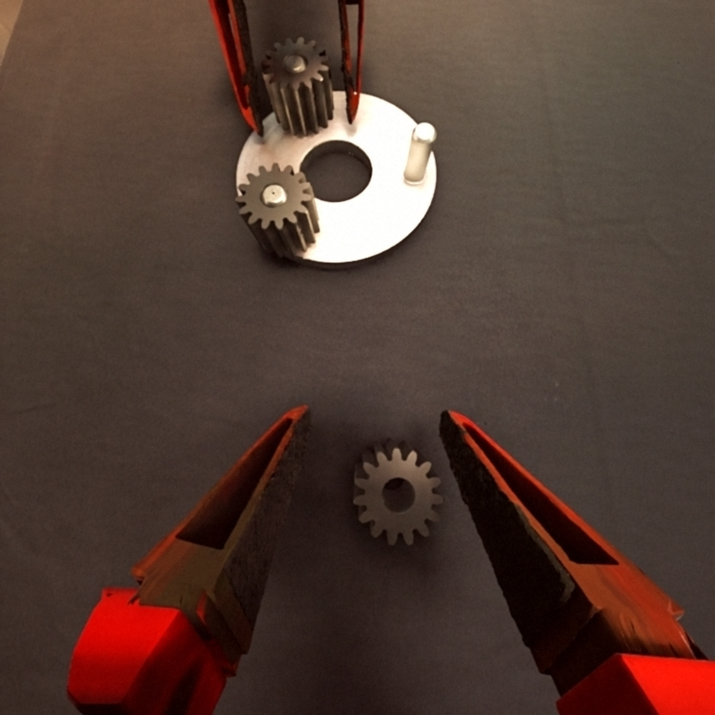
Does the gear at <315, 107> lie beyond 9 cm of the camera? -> yes
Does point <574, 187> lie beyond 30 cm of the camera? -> no
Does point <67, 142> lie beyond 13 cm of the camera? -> yes
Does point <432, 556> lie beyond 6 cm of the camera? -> yes
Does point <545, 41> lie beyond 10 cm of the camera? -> yes
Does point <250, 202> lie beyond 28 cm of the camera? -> no
